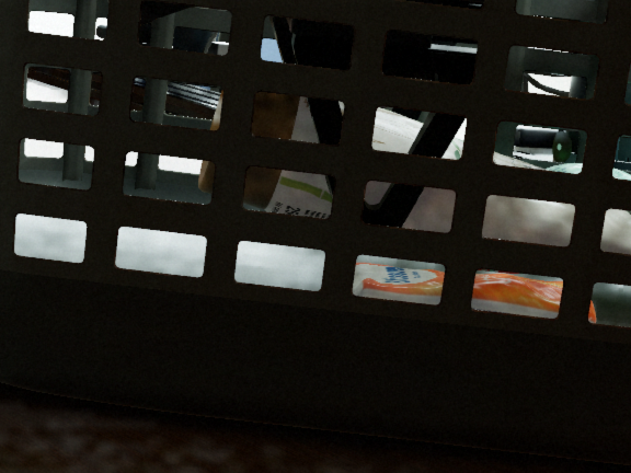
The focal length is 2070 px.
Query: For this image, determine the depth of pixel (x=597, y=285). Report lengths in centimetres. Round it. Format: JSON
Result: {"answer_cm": 83}
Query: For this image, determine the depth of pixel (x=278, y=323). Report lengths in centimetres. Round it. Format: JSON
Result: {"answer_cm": 63}
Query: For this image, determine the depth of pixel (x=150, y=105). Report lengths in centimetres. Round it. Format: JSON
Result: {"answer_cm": 85}
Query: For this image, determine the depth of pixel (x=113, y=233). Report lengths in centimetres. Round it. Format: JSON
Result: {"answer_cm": 62}
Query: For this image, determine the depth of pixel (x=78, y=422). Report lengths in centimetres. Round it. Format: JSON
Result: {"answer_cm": 63}
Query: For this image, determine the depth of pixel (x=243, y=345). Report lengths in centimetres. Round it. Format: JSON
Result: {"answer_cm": 63}
